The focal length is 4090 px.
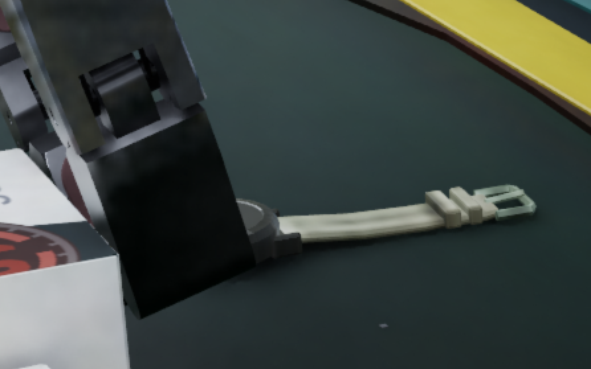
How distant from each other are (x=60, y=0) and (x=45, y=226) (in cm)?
7.0

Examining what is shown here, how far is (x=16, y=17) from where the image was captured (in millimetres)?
1009

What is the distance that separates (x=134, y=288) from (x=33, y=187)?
0.057m

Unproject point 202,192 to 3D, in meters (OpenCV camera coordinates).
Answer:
(-0.024, 0.002, 1.028)

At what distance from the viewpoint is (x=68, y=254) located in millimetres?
1023

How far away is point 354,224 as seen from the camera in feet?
4.176

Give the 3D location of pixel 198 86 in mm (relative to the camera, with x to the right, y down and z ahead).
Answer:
(-24, -24, 1015)

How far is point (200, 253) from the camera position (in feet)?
3.401

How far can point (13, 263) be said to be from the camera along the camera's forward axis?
1.019 metres

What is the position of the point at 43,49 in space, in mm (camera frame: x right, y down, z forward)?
(-62, -33, 1004)

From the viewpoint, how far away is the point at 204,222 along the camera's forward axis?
1033mm

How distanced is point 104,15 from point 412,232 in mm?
282

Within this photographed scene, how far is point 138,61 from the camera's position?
102.4 centimetres

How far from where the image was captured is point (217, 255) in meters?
1.039

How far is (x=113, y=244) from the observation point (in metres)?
1.030

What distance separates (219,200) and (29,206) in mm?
58
